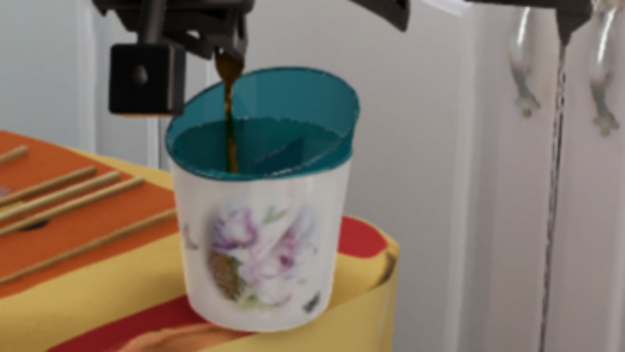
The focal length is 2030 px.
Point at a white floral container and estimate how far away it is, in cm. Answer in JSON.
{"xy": [233, 277], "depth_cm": 127.9}
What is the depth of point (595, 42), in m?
1.58
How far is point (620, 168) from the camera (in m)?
1.62
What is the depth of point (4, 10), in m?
2.04
